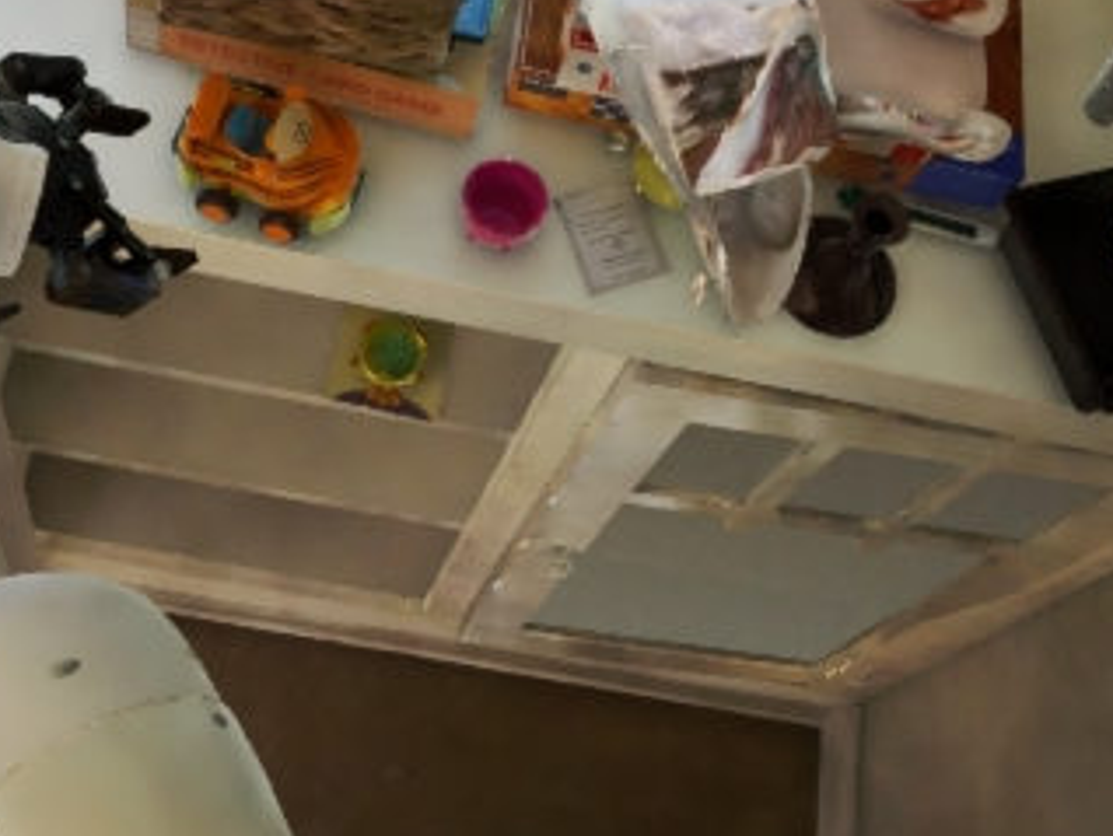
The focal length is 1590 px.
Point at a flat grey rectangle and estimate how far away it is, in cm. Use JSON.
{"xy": [624, 236], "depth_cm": 110.3}
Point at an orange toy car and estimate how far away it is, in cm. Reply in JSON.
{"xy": [211, 141], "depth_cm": 102.2}
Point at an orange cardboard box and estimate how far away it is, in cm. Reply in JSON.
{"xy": [442, 92], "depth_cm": 106.9}
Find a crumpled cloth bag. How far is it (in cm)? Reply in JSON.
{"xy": [698, 71], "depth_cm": 97.4}
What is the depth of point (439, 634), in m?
2.002
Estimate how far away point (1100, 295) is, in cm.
115.6
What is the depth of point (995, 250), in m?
1.160
